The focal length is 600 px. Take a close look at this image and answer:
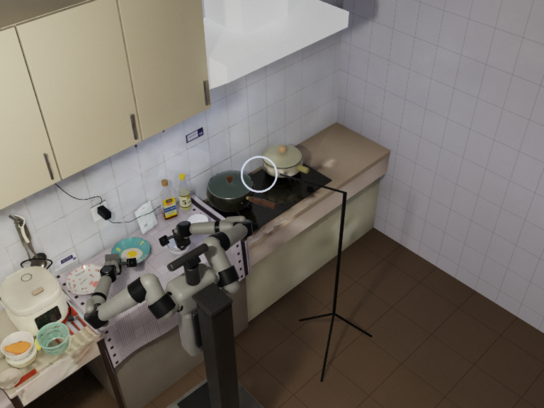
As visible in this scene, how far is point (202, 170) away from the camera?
343.4cm

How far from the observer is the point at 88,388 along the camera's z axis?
343.3 centimetres

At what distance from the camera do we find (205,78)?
265.1 cm

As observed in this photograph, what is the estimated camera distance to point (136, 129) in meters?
2.51

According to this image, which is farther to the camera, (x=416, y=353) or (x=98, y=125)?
(x=416, y=353)

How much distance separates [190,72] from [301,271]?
1.80 meters

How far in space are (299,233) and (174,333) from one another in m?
0.98

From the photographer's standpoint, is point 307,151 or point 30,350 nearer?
point 30,350

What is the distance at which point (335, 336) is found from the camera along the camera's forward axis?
12.120 ft

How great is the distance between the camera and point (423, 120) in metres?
3.61

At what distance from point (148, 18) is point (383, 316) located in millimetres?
2381

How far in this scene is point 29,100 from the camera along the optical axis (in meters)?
2.11

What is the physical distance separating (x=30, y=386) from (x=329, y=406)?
5.204ft

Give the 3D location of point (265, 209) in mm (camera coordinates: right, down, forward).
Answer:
(-35, 31, 3486)

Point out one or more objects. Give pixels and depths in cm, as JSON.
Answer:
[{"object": "white rice cooker", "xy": [42, 292], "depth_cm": 265.8}, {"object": "hanging utensils", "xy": [25, 230], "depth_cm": 267.8}, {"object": "dark cooking pot", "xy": [245, 201], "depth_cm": 333.5}, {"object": "white bowl", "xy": [27, 338], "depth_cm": 264.2}, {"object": "cookware", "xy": [280, 159], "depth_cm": 357.5}]

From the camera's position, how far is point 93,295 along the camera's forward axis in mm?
2515

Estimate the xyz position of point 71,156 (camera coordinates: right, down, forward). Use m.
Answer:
(-0.778, -0.186, 2.345)

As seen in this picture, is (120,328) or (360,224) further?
(360,224)
